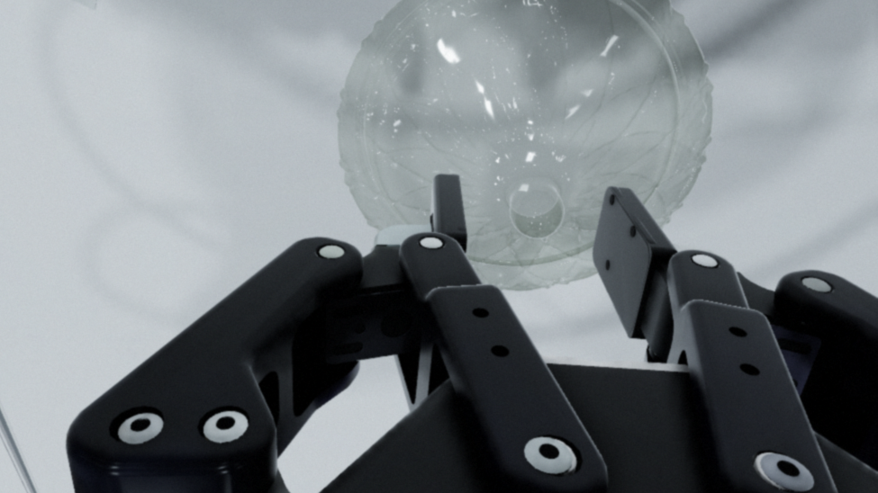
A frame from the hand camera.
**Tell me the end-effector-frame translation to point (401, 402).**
3.8 cm left; 13.1 cm down; 7.5 cm forward.

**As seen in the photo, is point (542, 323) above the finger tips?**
Nope.

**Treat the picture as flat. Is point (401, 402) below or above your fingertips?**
Below.

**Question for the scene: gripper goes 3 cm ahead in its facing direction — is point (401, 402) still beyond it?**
Yep.

